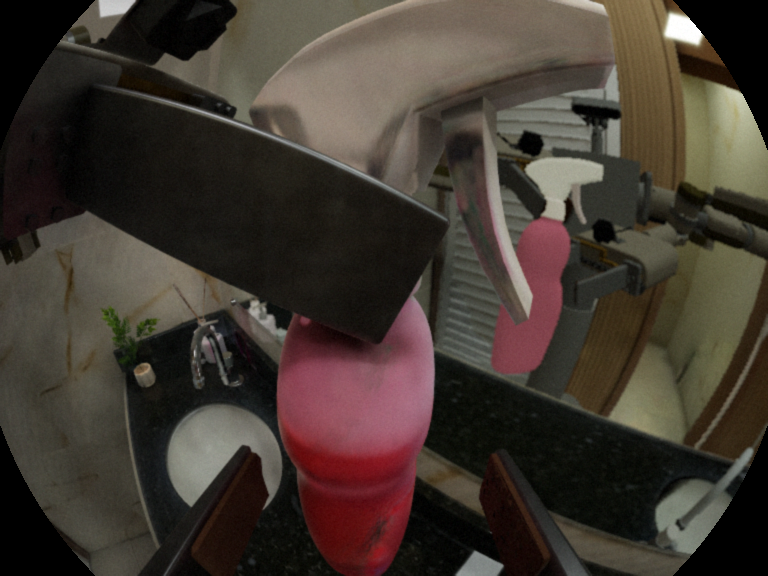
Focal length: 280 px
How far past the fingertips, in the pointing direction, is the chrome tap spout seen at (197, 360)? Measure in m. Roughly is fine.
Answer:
Approximately 0.31 m.
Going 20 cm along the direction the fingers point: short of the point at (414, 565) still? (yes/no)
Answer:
No.
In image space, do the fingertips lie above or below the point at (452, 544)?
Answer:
Above.
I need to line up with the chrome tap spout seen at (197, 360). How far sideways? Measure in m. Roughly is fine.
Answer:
Left: 0.32 m.
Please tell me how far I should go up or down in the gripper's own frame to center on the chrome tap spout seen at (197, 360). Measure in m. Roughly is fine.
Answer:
Down: 0.09 m.
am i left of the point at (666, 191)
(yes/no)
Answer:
Yes.
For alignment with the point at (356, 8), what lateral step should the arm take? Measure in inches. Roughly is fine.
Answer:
Left: 1 in.
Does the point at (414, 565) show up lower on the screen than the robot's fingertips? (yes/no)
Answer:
Yes.
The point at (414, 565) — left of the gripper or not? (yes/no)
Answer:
No.
